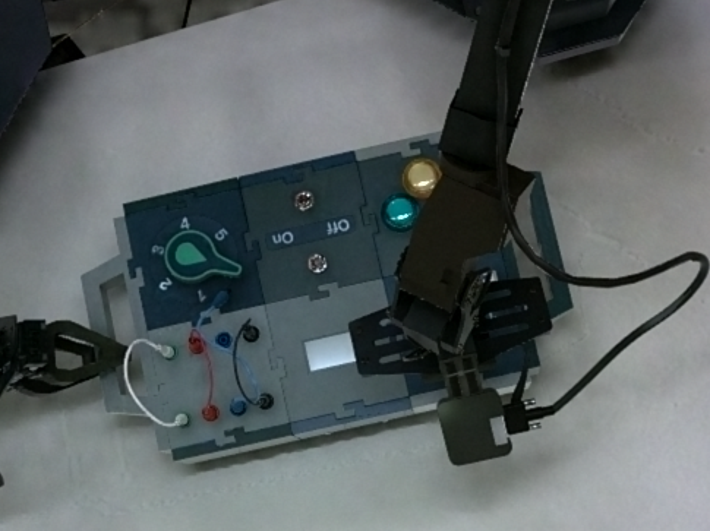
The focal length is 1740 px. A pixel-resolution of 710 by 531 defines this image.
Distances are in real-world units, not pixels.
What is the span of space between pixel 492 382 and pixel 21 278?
43.3cm

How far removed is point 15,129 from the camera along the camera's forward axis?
156.0 centimetres

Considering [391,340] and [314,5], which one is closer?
[391,340]

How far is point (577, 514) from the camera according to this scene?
58.24 inches

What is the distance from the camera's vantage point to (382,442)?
58.99 inches

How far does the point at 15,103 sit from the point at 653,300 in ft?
1.863

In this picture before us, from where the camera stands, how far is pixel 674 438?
4.868 feet

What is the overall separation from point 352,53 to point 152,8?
28.5 cm

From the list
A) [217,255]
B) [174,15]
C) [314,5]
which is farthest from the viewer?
[174,15]

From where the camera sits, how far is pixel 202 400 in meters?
1.432

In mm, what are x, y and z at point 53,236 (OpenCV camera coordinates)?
(-268, -26, 1543)

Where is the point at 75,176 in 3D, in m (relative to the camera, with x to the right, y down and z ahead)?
(-0.249, -0.080, 1.550)

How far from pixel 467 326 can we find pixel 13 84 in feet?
1.539

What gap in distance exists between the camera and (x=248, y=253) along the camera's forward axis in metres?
1.448

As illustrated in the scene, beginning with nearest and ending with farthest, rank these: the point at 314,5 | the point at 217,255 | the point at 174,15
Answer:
the point at 217,255, the point at 314,5, the point at 174,15

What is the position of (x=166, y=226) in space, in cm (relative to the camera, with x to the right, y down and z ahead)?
(-15.8, -3.3, 145.5)

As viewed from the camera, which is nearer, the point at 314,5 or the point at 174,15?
the point at 314,5

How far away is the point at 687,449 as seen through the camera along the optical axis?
148.2 cm

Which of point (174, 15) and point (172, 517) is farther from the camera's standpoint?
point (174, 15)

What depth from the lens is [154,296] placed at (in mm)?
1447

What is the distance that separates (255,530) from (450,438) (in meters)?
0.299

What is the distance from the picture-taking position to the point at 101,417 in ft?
4.976

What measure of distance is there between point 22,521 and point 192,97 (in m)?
0.401
